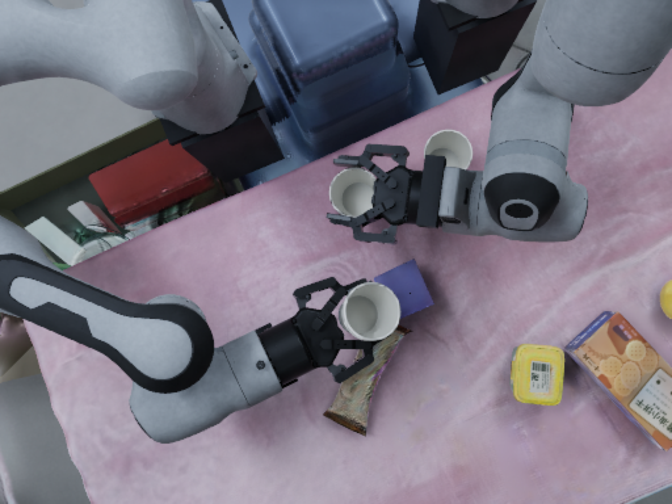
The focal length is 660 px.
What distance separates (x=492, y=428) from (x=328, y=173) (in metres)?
0.488

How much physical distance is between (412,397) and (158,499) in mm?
443

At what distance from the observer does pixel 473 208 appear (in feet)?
2.780

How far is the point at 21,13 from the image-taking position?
69.7 cm

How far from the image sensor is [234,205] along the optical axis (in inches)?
42.81

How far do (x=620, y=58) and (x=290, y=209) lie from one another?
2.115 ft

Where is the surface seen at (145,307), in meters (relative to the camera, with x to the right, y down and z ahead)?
(-0.209, 0.061, 0.718)

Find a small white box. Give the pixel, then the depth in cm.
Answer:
(85, 210), 149.0 cm

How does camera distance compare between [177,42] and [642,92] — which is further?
[642,92]

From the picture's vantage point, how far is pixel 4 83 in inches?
29.51

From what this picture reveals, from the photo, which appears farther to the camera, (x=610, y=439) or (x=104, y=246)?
(x=104, y=246)

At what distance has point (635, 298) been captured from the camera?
1.044 metres

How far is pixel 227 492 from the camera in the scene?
105.4 centimetres

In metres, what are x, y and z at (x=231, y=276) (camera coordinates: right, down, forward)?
(-0.172, 0.040, 1.079)

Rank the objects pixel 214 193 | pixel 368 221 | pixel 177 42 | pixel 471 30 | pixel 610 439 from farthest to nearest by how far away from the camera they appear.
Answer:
pixel 214 193, pixel 471 30, pixel 610 439, pixel 368 221, pixel 177 42

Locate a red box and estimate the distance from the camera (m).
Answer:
(205, 187), 1.407 m

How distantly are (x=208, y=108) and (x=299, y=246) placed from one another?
26.2 cm

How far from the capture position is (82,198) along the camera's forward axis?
1.585 meters

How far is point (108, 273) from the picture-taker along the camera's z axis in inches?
42.90
